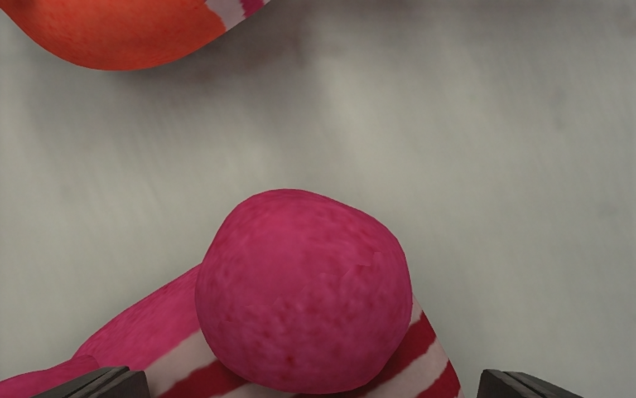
What left-right shift would put the TCP in line with the spot at pixel (601, 325)? Roughly is fine. Tell me briefly. Answer: 8 centimetres right or so.
Is the closest approach of the TCP's axis to the spot at pixel (614, 324) within 4 centimetres? Return a boolean. Answer: False
How far does the TCP still need to travel forward to reach the level of the spot at pixel (614, 324)? Roughly is fine. Tell me briefly. Answer: About 5 centimetres along the axis.
Depth to the spot at pixel (601, 325), please. Roughly is fine. Answer in a sentence. Answer: The spot at pixel (601, 325) sits about 19 centimetres away.
